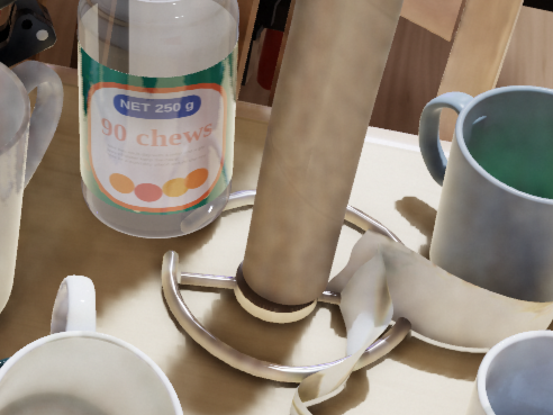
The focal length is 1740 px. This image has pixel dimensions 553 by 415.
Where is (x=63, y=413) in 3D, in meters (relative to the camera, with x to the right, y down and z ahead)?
(-0.089, 0.086, 0.721)

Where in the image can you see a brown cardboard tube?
[313, 194]

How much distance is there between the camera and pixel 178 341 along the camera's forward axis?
85.5cm

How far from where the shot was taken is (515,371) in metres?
0.79

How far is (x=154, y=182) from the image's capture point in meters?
0.86

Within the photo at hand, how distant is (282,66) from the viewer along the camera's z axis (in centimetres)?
78.7

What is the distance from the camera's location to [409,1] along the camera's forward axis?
3.244 ft

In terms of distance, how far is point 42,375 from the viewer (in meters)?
0.69

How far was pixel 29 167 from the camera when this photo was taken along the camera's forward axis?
0.86 m

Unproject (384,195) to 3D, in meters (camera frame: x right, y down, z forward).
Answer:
(0.059, -0.007, 0.957)

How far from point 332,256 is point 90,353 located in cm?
22.6

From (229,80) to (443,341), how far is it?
0.17 metres

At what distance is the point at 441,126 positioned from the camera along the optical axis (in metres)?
1.01
